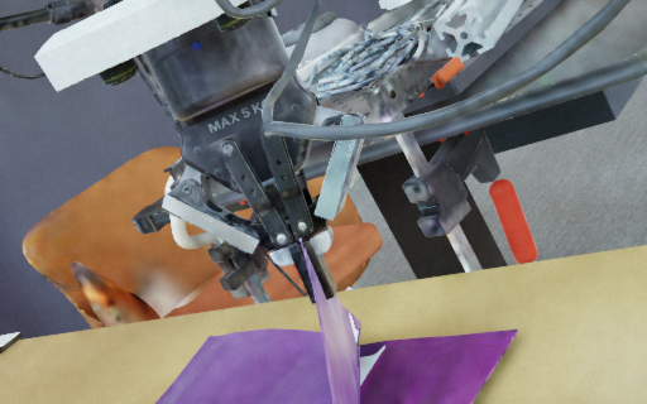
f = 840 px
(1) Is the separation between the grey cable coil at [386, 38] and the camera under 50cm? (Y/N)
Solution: N
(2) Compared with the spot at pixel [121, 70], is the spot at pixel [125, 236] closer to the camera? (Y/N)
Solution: N
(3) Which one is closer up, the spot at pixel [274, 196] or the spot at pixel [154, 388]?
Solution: Looks like the spot at pixel [274, 196].
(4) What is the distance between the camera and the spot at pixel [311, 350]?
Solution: Somewhere near 58.7cm.
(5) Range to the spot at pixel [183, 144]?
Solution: About 48.1cm.
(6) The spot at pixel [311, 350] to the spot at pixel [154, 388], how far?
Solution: Around 21.2cm, point to point.
